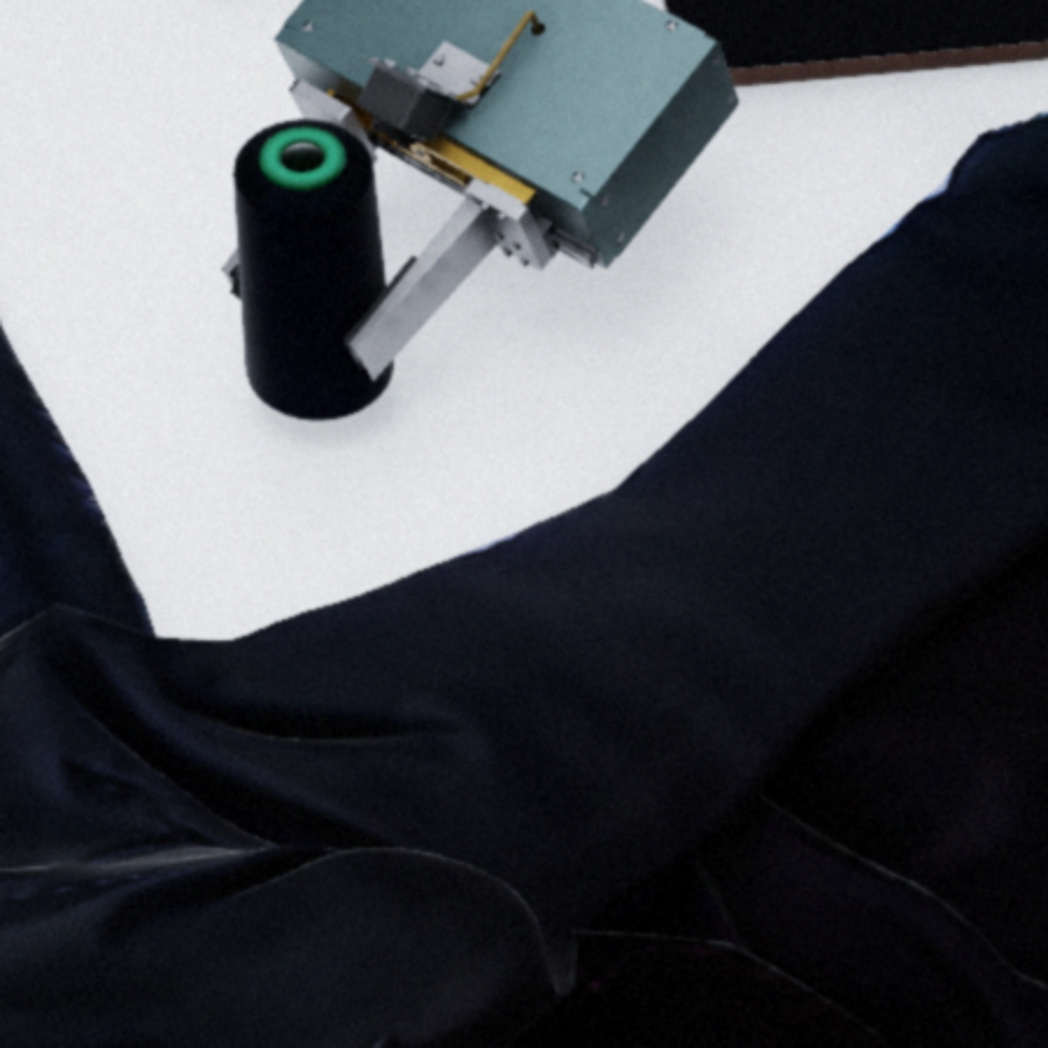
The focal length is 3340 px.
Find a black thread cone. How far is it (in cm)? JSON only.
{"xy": [294, 278], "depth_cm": 117.5}
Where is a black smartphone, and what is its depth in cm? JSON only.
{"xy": [944, 24], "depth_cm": 138.3}
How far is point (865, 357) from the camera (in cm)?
123.3
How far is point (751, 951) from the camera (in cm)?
102.5
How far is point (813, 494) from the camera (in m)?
1.168
